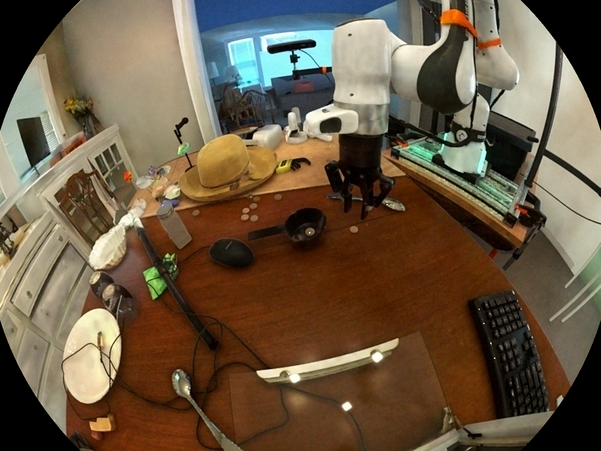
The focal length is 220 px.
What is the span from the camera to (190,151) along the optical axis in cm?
176.6

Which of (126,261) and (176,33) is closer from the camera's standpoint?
(126,261)

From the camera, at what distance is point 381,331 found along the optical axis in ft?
0.966

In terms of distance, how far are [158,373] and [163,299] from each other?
159 millimetres

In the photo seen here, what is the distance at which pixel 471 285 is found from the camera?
0.319 meters

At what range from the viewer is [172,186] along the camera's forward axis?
2.183 ft

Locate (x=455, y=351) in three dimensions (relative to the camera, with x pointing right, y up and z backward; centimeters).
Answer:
(24.5, -19.8, -24.0)

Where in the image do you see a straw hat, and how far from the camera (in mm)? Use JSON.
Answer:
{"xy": [254, 165], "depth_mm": 755}

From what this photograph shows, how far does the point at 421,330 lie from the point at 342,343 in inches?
5.15

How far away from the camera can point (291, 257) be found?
1.409 ft

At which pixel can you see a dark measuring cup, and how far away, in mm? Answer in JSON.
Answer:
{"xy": [306, 219], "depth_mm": 478}

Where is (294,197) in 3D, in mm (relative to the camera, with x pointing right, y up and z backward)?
(-16, 75, -583)

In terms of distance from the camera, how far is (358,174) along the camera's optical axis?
1.172 ft

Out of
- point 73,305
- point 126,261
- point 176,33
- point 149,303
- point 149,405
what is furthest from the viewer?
point 176,33

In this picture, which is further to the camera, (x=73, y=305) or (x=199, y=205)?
(x=73, y=305)

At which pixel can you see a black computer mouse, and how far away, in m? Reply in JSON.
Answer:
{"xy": [235, 253], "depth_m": 0.411}

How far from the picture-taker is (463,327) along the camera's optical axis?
10.43 inches

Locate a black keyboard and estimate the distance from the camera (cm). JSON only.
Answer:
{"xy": [512, 346], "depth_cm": 19.3}

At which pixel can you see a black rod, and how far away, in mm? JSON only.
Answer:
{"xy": [174, 290], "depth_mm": 354}

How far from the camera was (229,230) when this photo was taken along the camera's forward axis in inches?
20.01

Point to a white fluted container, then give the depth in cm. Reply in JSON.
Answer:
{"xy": [105, 256], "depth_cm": 47.0}

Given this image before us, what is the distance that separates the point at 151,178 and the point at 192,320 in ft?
1.811

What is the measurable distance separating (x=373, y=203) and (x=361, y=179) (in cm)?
5.1
